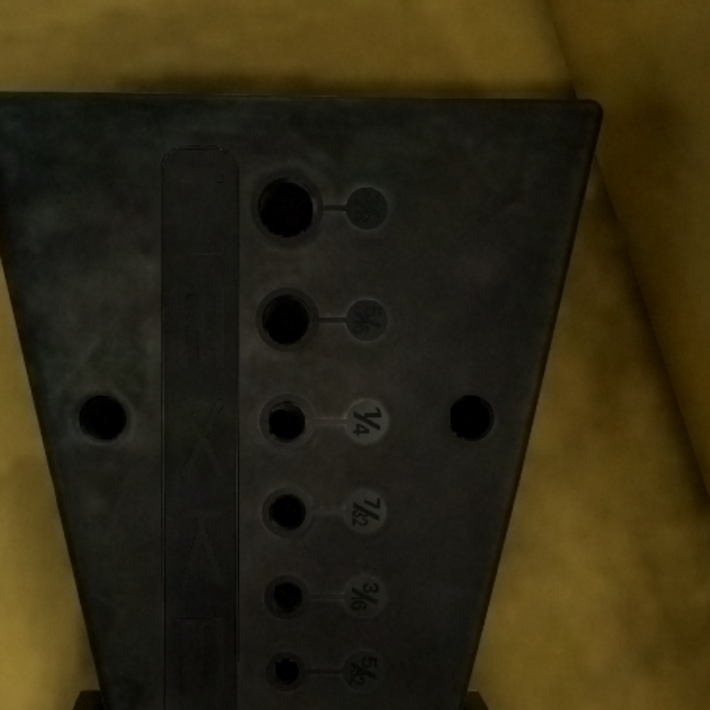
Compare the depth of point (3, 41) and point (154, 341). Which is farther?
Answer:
point (3, 41)
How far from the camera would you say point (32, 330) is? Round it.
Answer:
5 inches
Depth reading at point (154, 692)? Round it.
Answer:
5 inches
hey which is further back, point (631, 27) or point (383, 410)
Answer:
point (631, 27)
